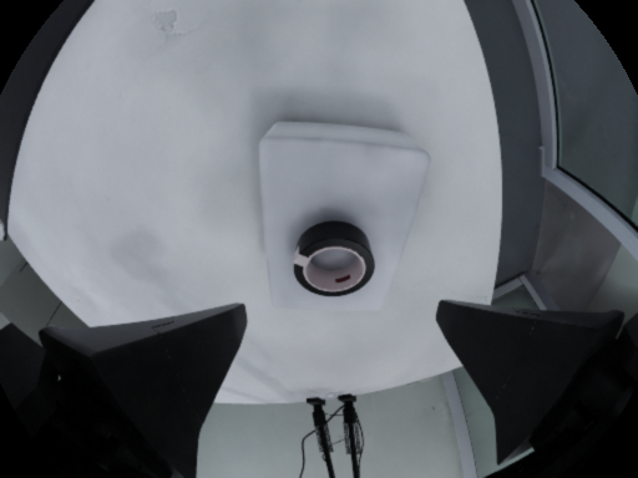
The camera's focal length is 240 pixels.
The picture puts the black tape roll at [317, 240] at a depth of 144 mm.
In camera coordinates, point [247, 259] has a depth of 252 mm.
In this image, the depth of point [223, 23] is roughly 116 mm.
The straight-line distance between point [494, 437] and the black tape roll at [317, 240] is 1594 mm.
